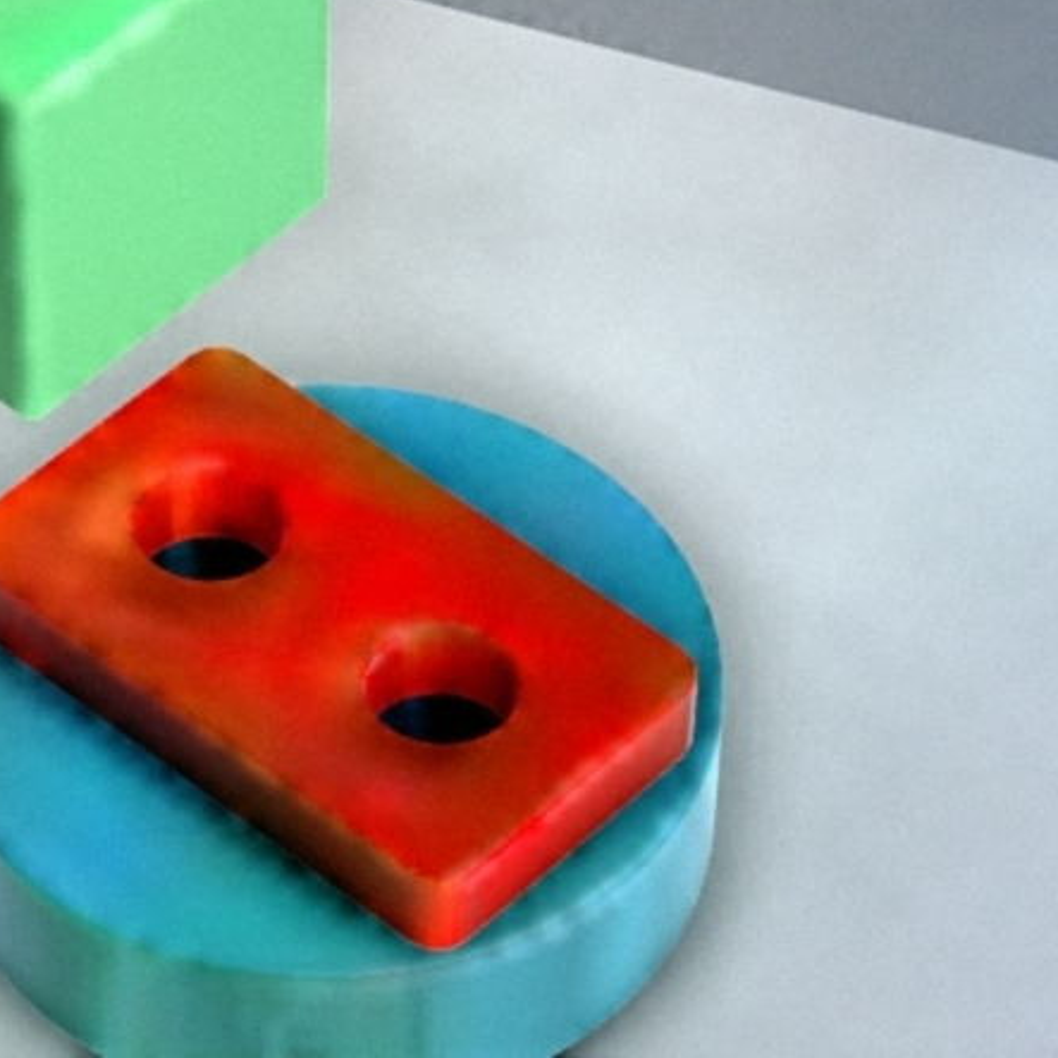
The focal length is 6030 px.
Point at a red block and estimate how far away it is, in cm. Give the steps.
Location: (385, 810)
Edges: (66, 449), (595, 830)
Span in pixels = √((595 − 66)² + (830 − 449)²) = 652 px
True span ≈ 4.4 cm
Depth = focal length × true span / span in pixels = 6030 × 4.4 / 652 = 40.7 cm
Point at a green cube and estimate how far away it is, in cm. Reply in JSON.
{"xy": [146, 146], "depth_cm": 35.7}
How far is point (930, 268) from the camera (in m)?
0.44
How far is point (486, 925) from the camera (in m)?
0.38
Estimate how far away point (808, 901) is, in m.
0.40
